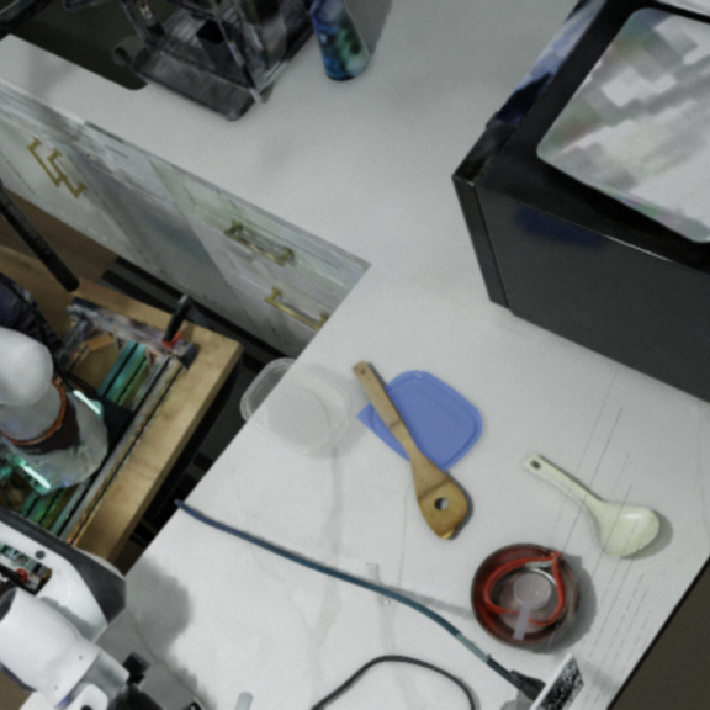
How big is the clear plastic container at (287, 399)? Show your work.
Physical span: about 15.1 cm
Opposite edges: (255, 378), (341, 436)
Span in pixels = sqrt((341 - 255)^2 + (436 - 378)^2) = 104 px
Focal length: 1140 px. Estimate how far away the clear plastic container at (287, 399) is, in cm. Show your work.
Distance from the camera = focal length * physical span / span in pixels = 1140 * 15.1 / 104 = 165.5 cm
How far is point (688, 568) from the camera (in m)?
1.388
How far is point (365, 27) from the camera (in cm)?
201.0
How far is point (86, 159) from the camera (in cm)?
243.4
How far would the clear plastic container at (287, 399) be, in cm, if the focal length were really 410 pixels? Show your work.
Distance from the camera = focal length * physical span / span in pixels = 410 * 15.1 / 104 = 59.5 cm
